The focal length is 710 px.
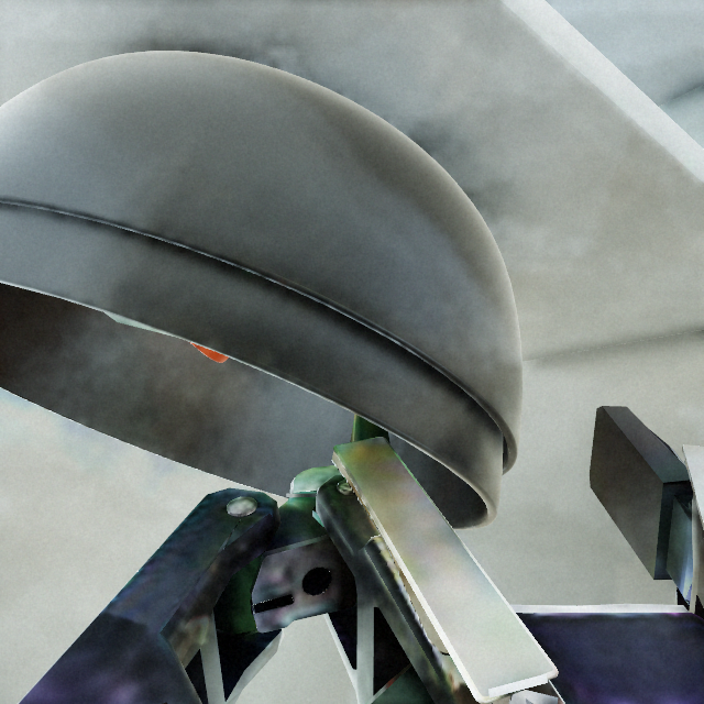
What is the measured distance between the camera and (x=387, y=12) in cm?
14.8

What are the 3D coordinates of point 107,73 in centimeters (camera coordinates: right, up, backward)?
(-5.0, 5.7, -14.7)

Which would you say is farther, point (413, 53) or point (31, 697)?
point (413, 53)

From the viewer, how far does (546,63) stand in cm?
14.7

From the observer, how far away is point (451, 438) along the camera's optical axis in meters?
0.139

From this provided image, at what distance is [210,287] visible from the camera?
0.391 ft

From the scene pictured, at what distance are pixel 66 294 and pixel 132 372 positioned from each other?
15.4 centimetres

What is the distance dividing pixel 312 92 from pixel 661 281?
0.118m

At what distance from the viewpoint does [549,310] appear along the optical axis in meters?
0.244

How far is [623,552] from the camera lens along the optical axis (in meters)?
0.213

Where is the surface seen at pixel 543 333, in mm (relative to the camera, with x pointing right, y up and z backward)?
(71, 7, -261)

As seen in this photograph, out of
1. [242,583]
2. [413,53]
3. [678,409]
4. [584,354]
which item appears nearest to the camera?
[242,583]

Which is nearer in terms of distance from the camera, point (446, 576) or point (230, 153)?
point (446, 576)

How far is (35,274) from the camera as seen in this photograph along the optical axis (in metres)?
0.117

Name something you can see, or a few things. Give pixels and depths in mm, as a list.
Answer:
- dark grey bowl [227, 142]: 131 mm

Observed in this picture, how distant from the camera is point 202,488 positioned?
38.2cm

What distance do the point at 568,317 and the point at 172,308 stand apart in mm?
165

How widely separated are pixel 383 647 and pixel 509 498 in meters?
0.172
